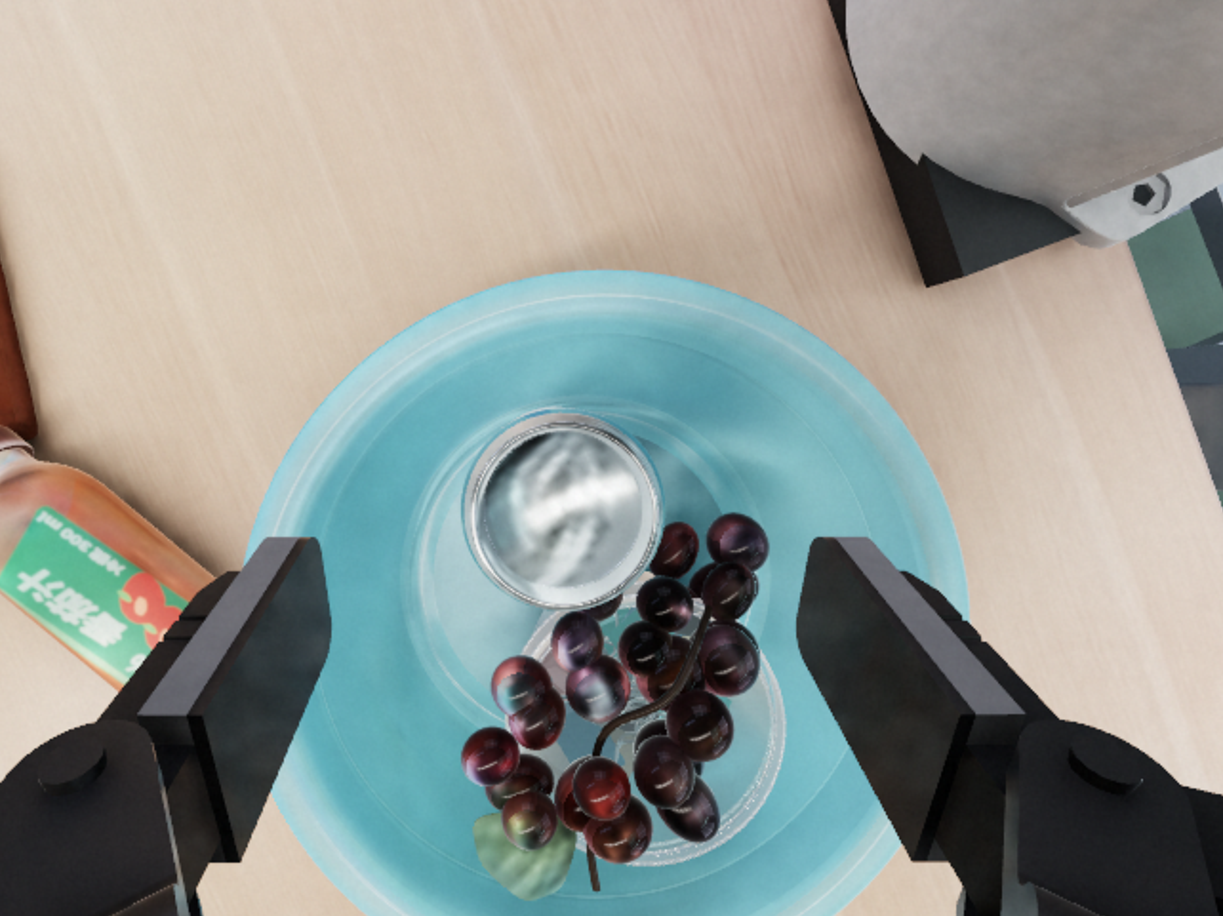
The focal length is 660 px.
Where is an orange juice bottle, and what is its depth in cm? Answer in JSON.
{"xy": [105, 560], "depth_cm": 24.3}
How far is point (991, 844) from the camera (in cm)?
6.4
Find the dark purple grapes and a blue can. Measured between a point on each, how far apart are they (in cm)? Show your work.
Dark purple grapes: pixel (684, 690), depth ≈ 19.6 cm
Blue can: pixel (524, 505), depth ≈ 17.2 cm
Gap in the image plane ≈ 7.4 cm
Depth gap = 19.6 - 17.2 = 2.4 cm
Straight-line distance = √(gap in the image plane² + depth gap²) = √(7.4² + 2.4²) = 7.8 cm
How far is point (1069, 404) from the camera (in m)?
0.281
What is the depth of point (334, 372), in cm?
28.1
